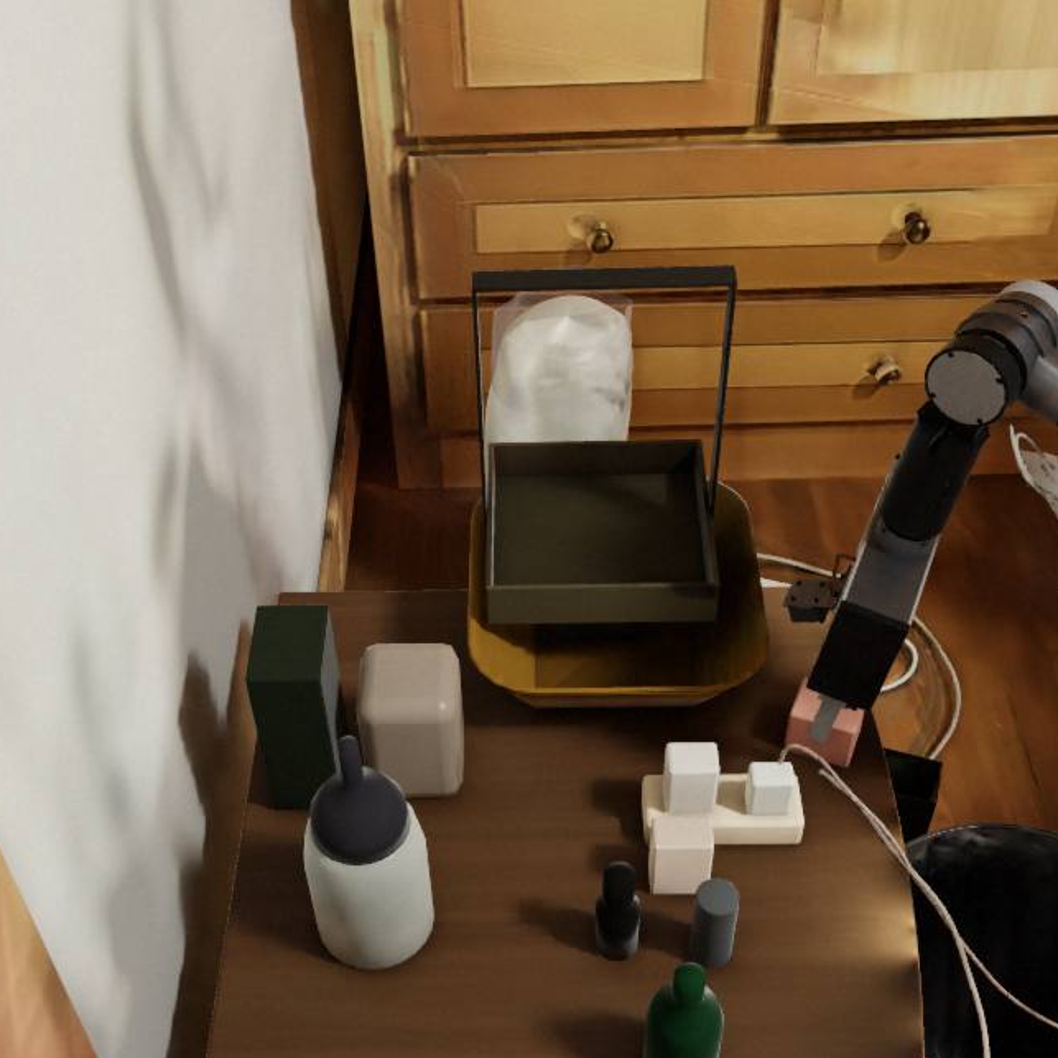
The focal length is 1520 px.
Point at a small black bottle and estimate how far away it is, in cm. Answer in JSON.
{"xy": [619, 930], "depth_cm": 98.6}
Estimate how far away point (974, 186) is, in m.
1.69
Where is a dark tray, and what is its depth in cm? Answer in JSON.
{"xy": [629, 509], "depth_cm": 120.0}
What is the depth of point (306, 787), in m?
1.09
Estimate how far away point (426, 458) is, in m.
2.01
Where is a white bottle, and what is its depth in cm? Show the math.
Location: (364, 884)
Edges: (304, 858), (425, 845)
Size in the image = sqrt((425 - 304)^2 + (858 - 845)^2) = 122 px
Real size ≈ 7.7 cm
Depth = focal length * real size / size in the image = 1520 * 7.7 / 122 = 95.9 cm
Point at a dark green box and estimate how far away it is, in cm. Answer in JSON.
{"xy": [303, 645], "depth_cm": 102.1}
